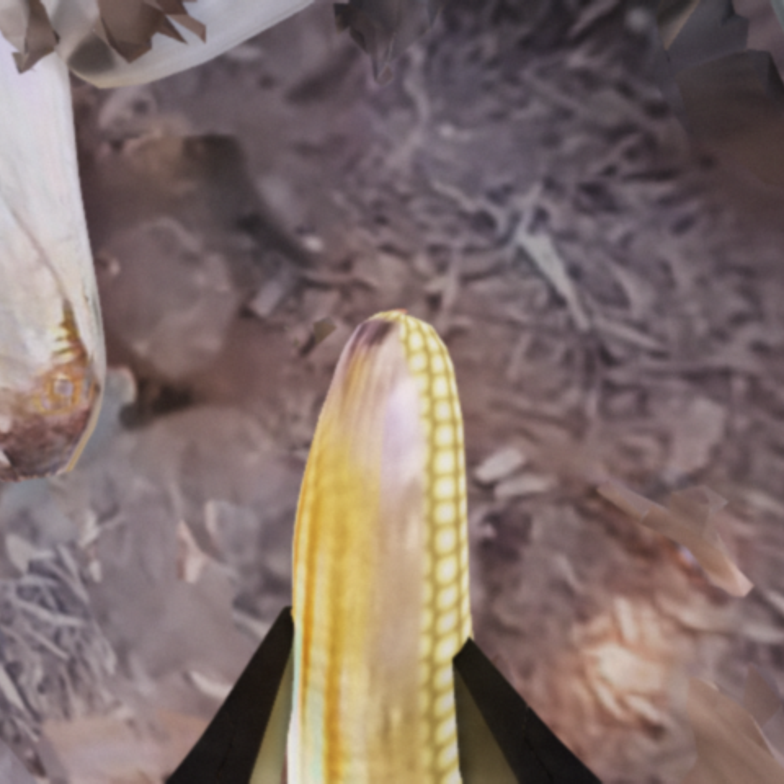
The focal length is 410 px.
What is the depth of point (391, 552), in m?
0.10
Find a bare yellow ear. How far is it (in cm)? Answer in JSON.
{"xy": [374, 699], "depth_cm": 9.2}
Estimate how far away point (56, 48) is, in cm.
13.5
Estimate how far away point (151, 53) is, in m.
0.14
